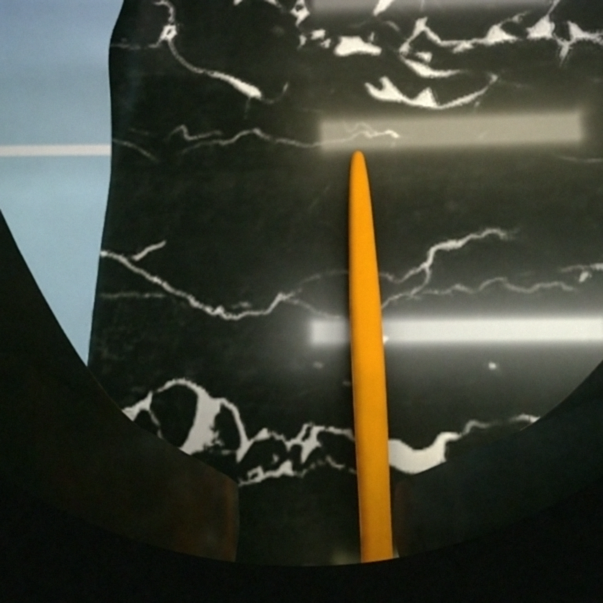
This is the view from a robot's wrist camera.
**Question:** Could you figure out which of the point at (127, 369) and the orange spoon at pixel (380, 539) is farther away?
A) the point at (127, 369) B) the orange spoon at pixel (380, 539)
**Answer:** A

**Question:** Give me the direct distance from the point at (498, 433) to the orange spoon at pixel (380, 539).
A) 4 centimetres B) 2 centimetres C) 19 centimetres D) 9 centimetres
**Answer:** A

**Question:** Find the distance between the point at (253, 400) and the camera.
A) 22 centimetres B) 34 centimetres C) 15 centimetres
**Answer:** C

